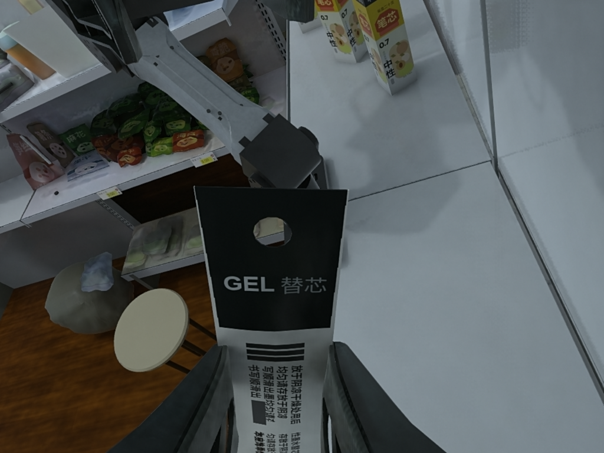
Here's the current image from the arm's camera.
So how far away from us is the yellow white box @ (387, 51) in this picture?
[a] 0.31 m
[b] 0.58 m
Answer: b
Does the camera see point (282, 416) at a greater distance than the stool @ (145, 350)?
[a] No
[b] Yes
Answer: a
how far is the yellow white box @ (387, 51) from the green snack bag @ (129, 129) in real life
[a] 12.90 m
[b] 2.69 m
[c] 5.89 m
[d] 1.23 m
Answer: d
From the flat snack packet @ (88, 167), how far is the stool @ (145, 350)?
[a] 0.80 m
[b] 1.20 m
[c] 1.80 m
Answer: a
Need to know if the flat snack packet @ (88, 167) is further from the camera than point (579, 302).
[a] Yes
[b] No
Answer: a
